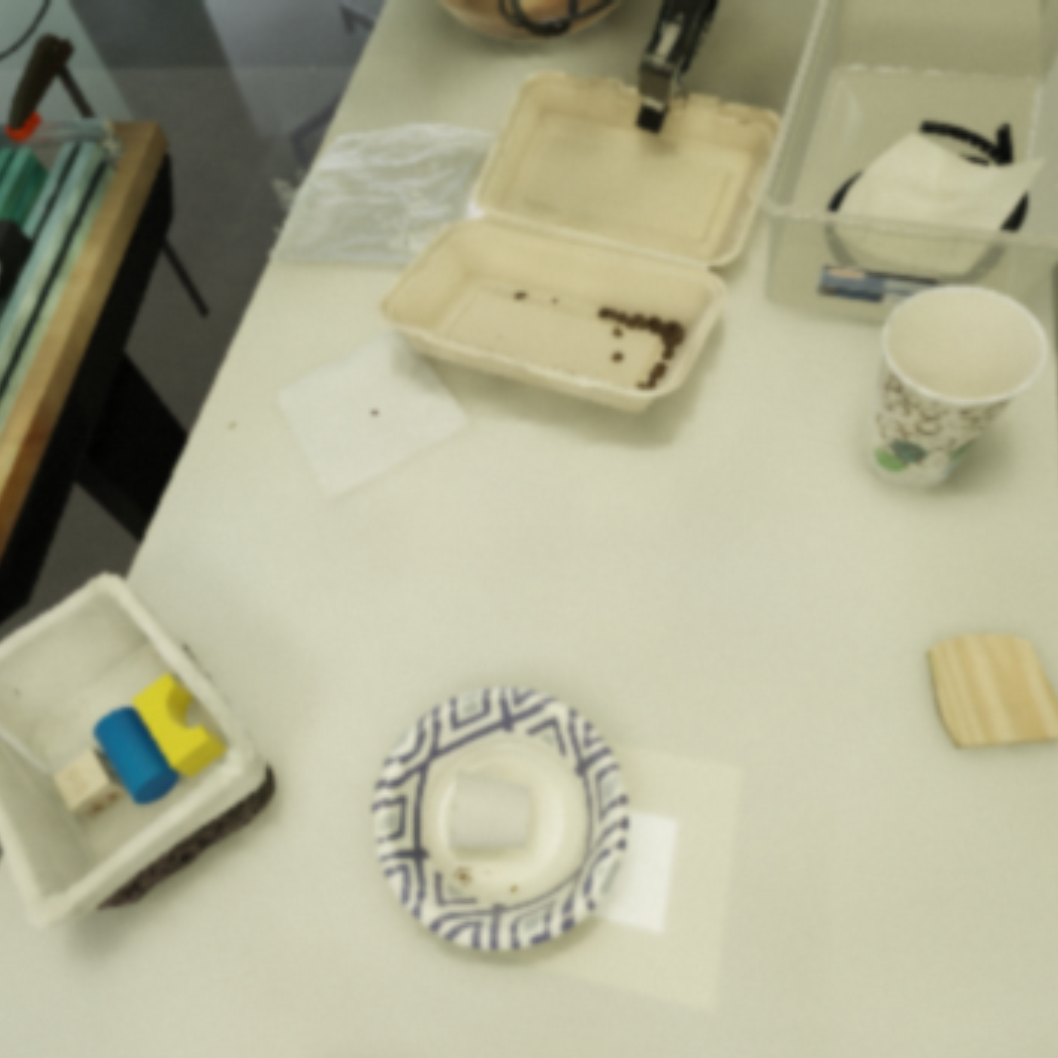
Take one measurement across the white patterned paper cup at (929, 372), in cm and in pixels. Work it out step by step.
Actual size ≈ 8.7 cm
Edges: (882, 329), (988, 427)
Size in pixels = √((988 − 882)² + (427 − 329)²) = 144 px
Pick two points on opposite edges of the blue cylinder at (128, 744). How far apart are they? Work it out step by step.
Actual size ≈ 6.7 cm
Edges: (108, 713), (162, 797)
Size in pixels = √((162 − 108)² + (797 − 713)²) = 100 px
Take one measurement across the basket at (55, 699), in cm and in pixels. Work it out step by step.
Actual size ≈ 18.6 cm
Edges: (9, 636), (171, 875)
Size in pixels = √((171 − 9)² + (875 − 636)²) = 289 px
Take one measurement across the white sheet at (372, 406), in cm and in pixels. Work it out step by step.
Actual size ≈ 12.6 cm
Edges: (299, 446), (435, 372)
Size in pixels = √((435 − 299)² + (446 − 372)²) = 155 px
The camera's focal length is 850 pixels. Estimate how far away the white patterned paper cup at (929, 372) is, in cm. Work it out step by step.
Depth = focal length × actual size / size in pixels = 850 × 8.7 / 144 = 51.4 cm
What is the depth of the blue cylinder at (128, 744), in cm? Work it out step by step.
Depth = focal length × actual size / size in pixels = 850 × 6.7 / 100 = 57.0 cm
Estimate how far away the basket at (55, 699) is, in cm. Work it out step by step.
Depth = focal length × actual size / size in pixels = 850 × 18.6 / 289 = 54.7 cm
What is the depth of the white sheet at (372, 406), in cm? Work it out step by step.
Depth = focal length × actual size / size in pixels = 850 × 12.6 / 155 = 69.1 cm
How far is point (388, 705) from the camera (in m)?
0.582
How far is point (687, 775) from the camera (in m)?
0.528
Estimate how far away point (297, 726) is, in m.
0.586
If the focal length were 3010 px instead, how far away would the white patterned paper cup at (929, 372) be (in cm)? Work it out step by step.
Depth = focal length × actual size / size in pixels = 3010 × 8.7 / 144 = 181.9 cm
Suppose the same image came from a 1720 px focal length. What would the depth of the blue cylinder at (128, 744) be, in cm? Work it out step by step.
Depth = focal length × actual size / size in pixels = 1720 × 6.7 / 100 = 115.2 cm
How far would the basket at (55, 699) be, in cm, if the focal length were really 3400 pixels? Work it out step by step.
Depth = focal length × actual size / size in pixels = 3400 × 18.6 / 289 = 218.8 cm
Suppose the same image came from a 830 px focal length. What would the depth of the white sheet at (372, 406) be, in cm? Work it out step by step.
Depth = focal length × actual size / size in pixels = 830 × 12.6 / 155 = 67.5 cm
